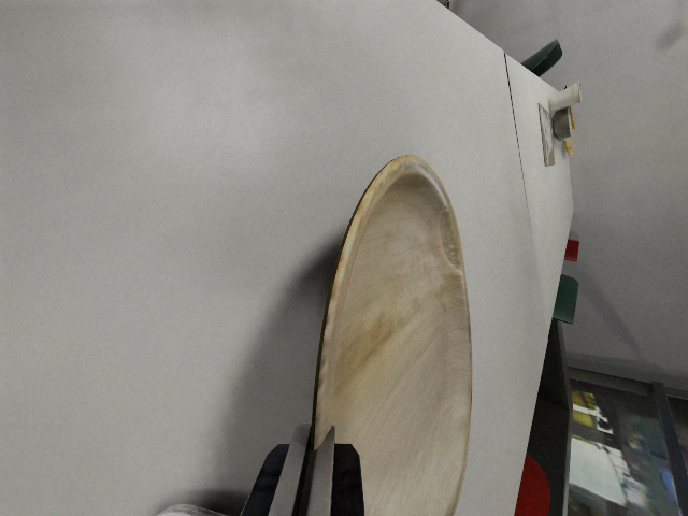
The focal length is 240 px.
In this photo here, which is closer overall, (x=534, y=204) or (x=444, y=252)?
(x=444, y=252)

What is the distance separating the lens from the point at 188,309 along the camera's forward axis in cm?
10.2

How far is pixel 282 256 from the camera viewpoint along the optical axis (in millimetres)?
133

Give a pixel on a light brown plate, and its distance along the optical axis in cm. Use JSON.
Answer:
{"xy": [377, 328], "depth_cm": 14.8}

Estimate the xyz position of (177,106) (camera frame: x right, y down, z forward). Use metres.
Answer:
(-0.072, -0.066, 0.104)

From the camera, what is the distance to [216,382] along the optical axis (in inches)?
4.25

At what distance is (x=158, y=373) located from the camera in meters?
0.094

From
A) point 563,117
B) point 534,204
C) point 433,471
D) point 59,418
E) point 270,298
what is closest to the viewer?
point 59,418

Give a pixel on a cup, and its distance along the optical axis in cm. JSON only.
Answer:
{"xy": [571, 95], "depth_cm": 93.7}

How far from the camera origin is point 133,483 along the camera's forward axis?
88 millimetres

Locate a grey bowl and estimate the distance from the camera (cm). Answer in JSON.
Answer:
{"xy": [564, 131], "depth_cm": 101.5}

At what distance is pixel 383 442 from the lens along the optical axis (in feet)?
0.494

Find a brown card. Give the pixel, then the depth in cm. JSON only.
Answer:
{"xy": [546, 119], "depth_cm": 91.0}

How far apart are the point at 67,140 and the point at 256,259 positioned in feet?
0.251

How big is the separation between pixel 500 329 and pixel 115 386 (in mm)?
462

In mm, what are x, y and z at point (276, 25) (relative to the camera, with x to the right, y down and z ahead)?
(-39, -136, 140)

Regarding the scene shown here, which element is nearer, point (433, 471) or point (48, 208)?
point (48, 208)

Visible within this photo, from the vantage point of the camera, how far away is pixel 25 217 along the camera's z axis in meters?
0.075

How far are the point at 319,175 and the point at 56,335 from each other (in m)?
0.135

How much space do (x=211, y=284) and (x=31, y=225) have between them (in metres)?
0.055

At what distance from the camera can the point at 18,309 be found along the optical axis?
73mm
